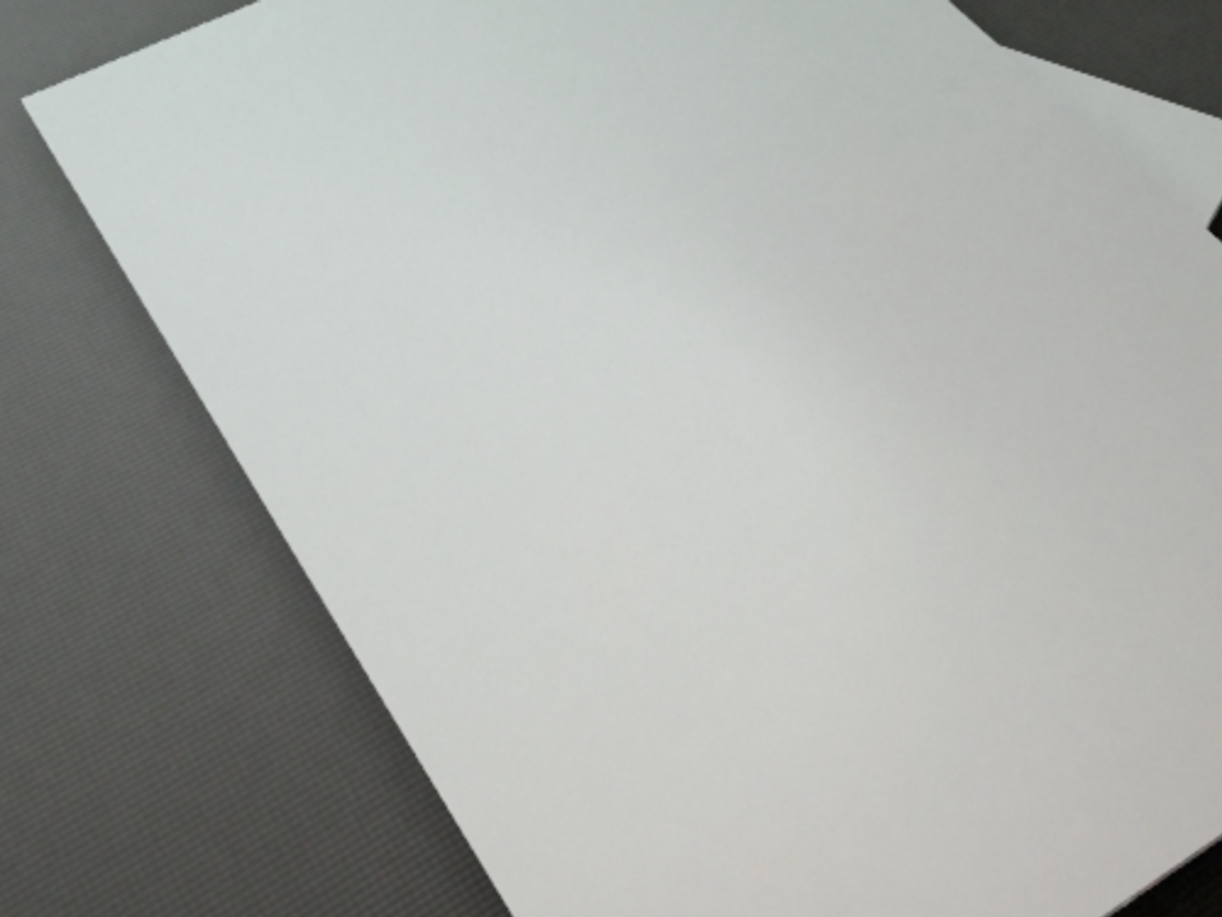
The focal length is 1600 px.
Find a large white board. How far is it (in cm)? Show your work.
Pixel: (600, 306)
Edges: (354, 651), (1145, 173)
Apparent span = √((1145 − 354)² + (651 − 173)²) = 924 px
Real span ≈ 20.0 cm
Depth = focal length × real span ÷ apparent span = 1600 × 20.0 ÷ 924 = 34.6 cm
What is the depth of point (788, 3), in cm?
39.1
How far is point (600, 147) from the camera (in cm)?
36.6
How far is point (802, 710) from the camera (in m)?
0.288
